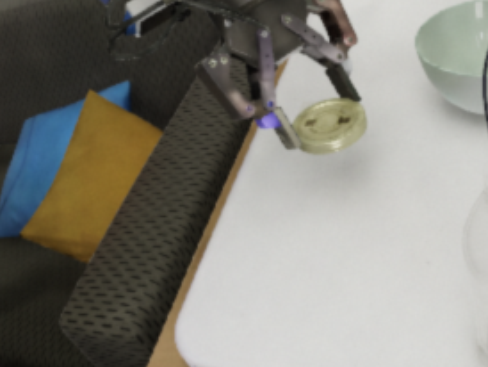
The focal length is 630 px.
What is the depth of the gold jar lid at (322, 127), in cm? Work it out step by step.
True size ≈ 5.8 cm
Opposite edges: (299, 135), (364, 115)
Size in the image = √((364 - 299)² + (135 - 115)²) = 68 px
Distance from the camera = focal length · true size / size in the image = 630 · 5.8 / 68 = 53.7 cm
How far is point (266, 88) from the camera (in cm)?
50.0
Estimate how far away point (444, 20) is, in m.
0.64
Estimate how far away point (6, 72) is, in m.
1.12
